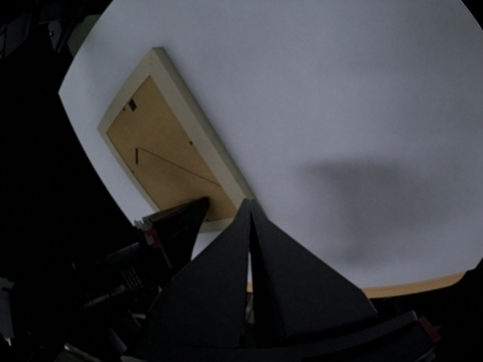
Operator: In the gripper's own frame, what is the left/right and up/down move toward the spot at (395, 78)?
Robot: The alignment correction needed for the spot at (395, 78) in the gripper frame is 13 cm to the right and 10 cm up.
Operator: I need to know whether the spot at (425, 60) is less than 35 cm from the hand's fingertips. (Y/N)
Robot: Y
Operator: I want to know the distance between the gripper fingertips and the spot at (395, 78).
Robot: Estimated at 17 cm.
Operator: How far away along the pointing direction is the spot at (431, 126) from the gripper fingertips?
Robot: That'd be 3 cm.
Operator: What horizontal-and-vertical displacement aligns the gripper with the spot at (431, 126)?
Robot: 17 cm to the right and 7 cm up should do it.
